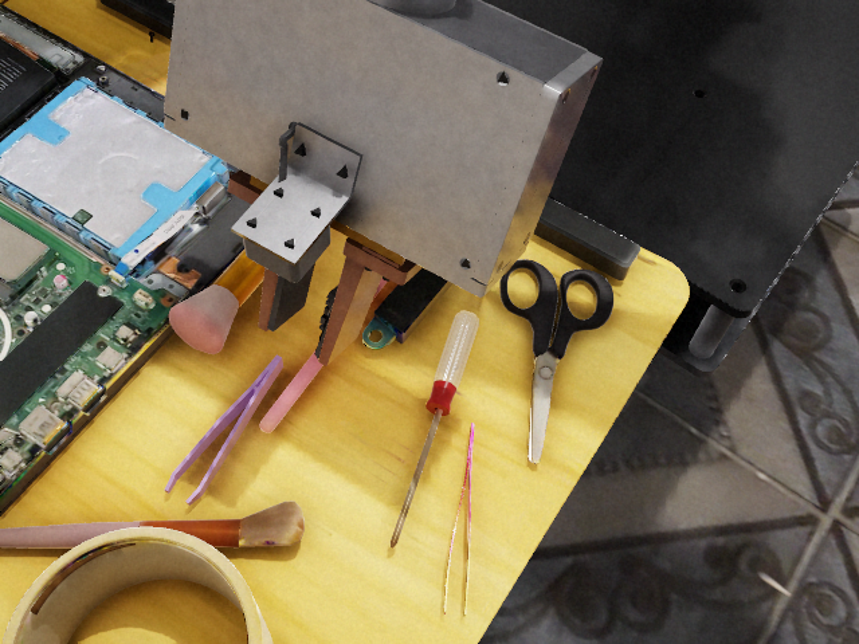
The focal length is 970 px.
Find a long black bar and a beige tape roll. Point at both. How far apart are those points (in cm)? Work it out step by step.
Long black bar: pixel (567, 224), depth ≈ 48.4 cm
Beige tape roll: pixel (50, 612), depth ≈ 35.4 cm
Offset in the image plane ≈ 25.7 cm
Depth offset = 48.4 - 35.4 = 13.0 cm
Straight-line distance = sqrt(offset in the image plane^2 + depth offset^2) = sqrt(25.7^2 + 13.0^2) = 28.8 cm
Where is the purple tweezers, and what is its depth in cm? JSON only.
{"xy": [262, 388], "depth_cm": 43.2}
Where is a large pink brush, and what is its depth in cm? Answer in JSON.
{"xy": [215, 311], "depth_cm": 43.2}
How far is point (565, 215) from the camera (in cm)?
48.7
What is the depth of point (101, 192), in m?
0.475
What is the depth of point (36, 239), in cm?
45.8
